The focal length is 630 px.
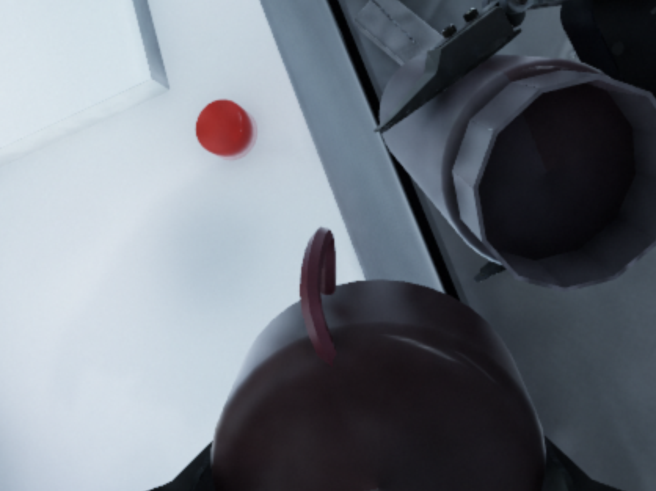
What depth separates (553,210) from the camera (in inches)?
8.16

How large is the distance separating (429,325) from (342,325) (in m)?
0.017

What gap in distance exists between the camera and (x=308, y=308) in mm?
115

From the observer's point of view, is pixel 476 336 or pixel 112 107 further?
pixel 112 107

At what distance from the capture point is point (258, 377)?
4.80 inches

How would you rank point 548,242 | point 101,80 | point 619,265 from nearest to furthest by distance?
point 619,265
point 548,242
point 101,80

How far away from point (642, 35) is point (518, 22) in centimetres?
4.7

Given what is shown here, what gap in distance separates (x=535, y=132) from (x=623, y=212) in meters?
0.041

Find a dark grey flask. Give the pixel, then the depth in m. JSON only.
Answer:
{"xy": [561, 179], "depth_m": 0.204}

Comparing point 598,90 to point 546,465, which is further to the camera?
point 598,90

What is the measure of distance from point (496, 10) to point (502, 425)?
159 mm

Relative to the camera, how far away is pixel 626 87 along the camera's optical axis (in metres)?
0.170

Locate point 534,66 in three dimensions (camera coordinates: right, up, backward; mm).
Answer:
(65, 56, -194)

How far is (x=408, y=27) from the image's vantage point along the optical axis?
0.735 m

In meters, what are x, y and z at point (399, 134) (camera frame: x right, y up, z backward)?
(0.033, 0.051, -0.290)

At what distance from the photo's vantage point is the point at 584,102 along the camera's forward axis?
0.646ft

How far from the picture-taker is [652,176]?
0.634 feet

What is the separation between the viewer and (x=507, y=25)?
223mm
